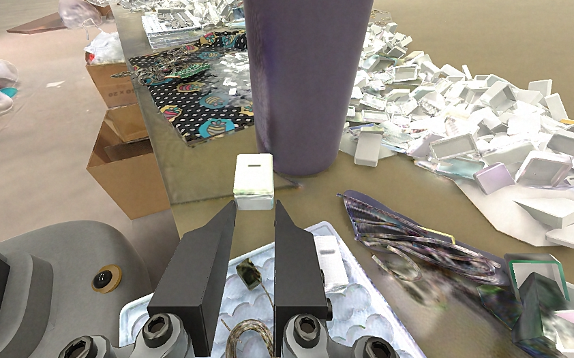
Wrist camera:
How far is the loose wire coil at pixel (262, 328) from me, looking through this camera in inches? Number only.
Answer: 4.4
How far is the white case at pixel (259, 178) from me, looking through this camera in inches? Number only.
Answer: 4.3
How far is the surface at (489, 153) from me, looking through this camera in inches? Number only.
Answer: 7.0
